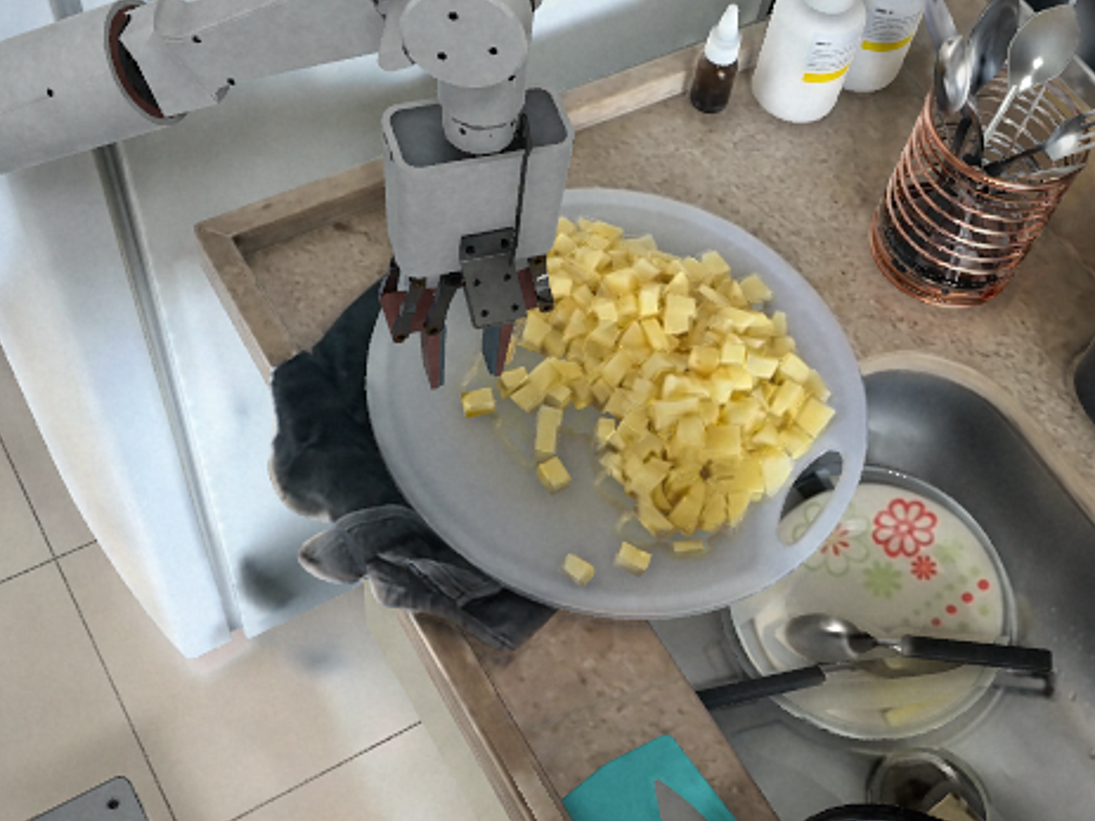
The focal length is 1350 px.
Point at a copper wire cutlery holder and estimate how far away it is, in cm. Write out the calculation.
Location: (880, 247)
Edge pixels: (891, 175), (1030, 249)
Size in pixels = sqrt((1030 - 891)^2 + (249 - 175)^2) = 157 px
Actual size: about 10.6 cm
Distance from the camera = focal length * actual size / size in pixels = 1350 * 10.6 / 157 = 91.1 cm
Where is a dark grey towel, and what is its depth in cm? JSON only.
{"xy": [310, 417], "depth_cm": 81.9}
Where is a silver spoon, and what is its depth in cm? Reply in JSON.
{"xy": [1044, 34], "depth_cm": 87.4}
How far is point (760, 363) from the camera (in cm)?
86.6
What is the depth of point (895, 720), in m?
0.922
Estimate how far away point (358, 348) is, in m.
0.870
